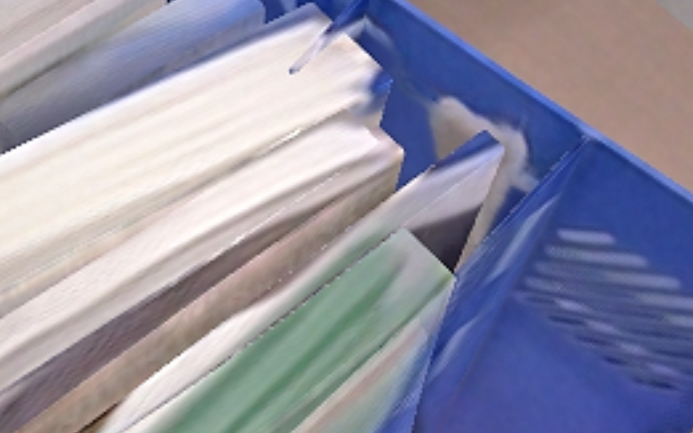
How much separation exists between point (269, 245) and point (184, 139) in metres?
0.040

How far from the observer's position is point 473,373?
51.4 cm

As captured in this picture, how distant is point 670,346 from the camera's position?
1.437ft

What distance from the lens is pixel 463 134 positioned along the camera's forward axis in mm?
431

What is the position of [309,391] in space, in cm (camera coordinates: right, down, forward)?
(-1.0, 4.5, 34.8)

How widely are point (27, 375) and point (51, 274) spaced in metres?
0.031

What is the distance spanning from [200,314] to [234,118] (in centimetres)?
5.9

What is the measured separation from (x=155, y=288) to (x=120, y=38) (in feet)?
0.303

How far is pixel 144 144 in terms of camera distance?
1.259 ft

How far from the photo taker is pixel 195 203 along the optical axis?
1.250ft

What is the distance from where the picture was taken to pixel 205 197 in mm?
382

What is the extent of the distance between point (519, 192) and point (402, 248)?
7.6cm

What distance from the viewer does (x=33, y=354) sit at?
0.352 m

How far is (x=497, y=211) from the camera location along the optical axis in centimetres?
44.6

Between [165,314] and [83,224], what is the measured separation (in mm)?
34

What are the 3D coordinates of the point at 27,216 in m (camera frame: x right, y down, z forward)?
(-0.088, 0.000, 0.367)

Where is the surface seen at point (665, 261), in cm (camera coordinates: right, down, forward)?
(9.4, 1.4, 41.5)

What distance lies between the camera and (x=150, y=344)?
36.7cm
